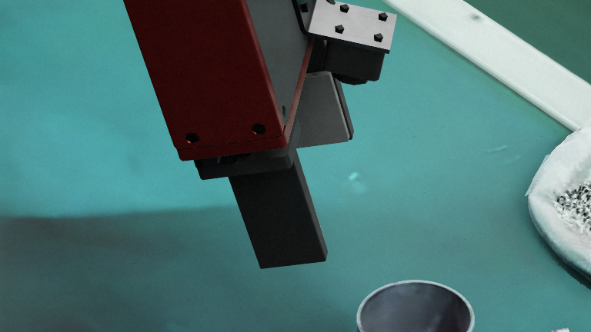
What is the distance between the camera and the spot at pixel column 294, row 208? 0.874 m
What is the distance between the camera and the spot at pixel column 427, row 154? 1.143 m
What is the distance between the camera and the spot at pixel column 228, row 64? 0.806 m
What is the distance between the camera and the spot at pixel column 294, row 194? 0.869 m
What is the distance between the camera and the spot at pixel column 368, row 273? 1.065 m
